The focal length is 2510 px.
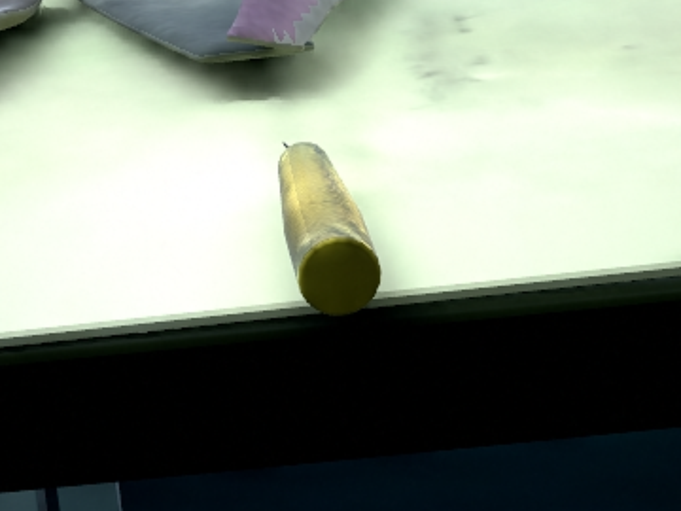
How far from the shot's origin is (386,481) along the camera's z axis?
229.2 cm

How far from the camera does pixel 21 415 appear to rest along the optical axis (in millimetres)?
548

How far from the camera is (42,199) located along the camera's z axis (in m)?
0.613

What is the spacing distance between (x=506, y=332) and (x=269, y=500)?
174.1 cm

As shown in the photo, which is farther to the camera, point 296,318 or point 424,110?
point 424,110

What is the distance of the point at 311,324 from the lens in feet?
1.792

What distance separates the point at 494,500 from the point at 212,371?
1.718 m

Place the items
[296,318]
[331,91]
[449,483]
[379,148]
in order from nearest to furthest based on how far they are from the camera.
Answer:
[296,318]
[379,148]
[331,91]
[449,483]

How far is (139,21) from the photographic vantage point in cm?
70.3

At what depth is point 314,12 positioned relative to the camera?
0.680 m

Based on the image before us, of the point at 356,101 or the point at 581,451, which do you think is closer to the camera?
the point at 356,101

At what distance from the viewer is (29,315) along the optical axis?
551 millimetres

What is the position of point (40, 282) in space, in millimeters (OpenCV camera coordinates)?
(-68, 6, 567)

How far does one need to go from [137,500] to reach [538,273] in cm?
176.8

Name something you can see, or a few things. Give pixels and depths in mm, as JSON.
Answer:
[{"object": "yellow handled awl", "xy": [337, 233], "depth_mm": 530}]

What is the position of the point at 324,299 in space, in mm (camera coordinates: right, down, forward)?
(-3, 9, 531)

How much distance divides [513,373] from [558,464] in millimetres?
1761

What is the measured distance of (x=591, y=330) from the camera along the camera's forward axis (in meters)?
0.550
